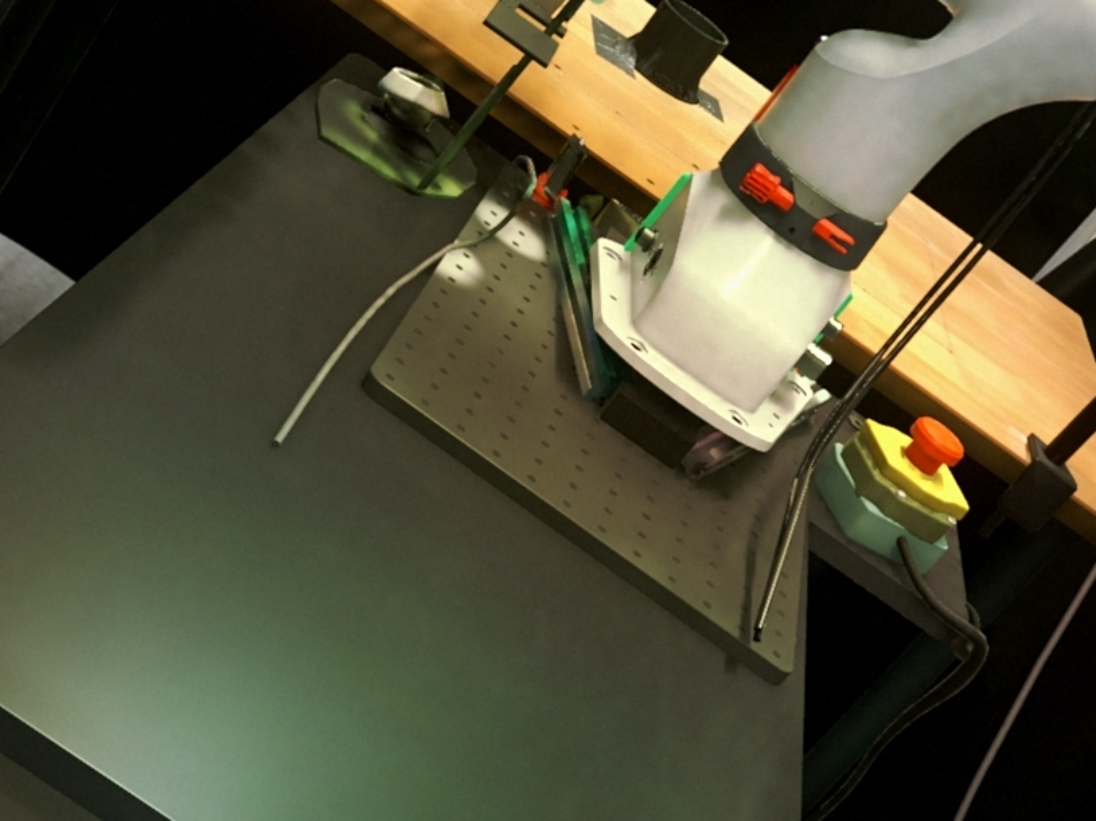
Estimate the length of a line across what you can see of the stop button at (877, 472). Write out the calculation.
Physical size ≈ 10.4 cm
Opposite edges: (831, 447), (962, 517)
Apparent size = sqrt((962 - 831)^2 + (517 - 447)^2) = 149 px
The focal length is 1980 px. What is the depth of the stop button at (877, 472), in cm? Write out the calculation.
Depth = focal length * physical size / apparent size = 1980 * 10.4 / 149 = 138.2 cm
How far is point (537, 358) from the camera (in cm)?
129.2
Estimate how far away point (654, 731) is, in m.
1.04
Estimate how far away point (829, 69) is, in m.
1.29
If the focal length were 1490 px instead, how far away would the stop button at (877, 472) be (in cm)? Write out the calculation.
Depth = focal length * physical size / apparent size = 1490 * 10.4 / 149 = 104.0 cm
